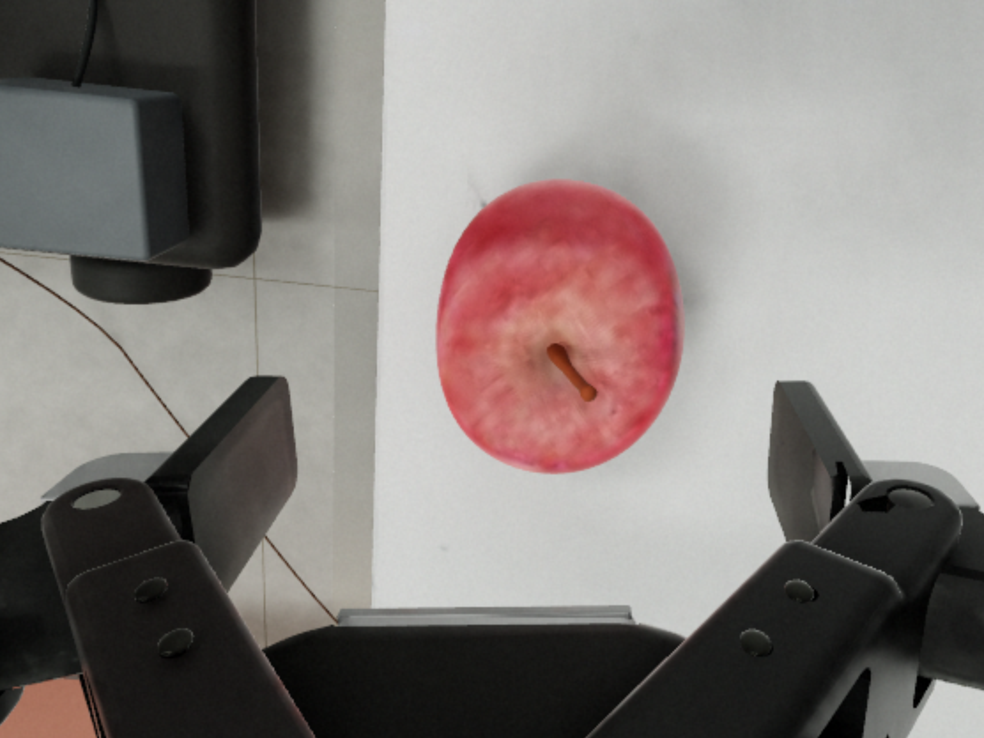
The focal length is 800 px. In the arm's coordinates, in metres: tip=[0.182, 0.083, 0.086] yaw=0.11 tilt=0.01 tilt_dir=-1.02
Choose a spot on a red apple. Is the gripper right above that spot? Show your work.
Red apple: at (577, 284)
Spot straight below the gripper: (547, 330)
Error right in the picture ≈ 0.007 m
Error up in the picture ≈ 0.012 m
Picture right, in the arm's axes = (cos(yaw), sin(yaw)) = (cos(0.11), sin(0.11)) = (0.994, 0.110)
Picture up, in the arm's axes = (-sin(yaw), cos(yaw)) = (-0.110, 0.994)
Move = error right × picture right + error up × picture up = 0.007 × (0.994, 0.110) + 0.012 × (-0.110, 0.994) = (0.006, 0.013) m
New position = tip + move = (0.182, 0.083) + (0.006, 0.013) = (0.188, 0.096) m
Distance to move = √(0.006² + 0.013²) = 0.014 m
Lined up (within 0.02 m)? 0.014 < 0.02, so yes
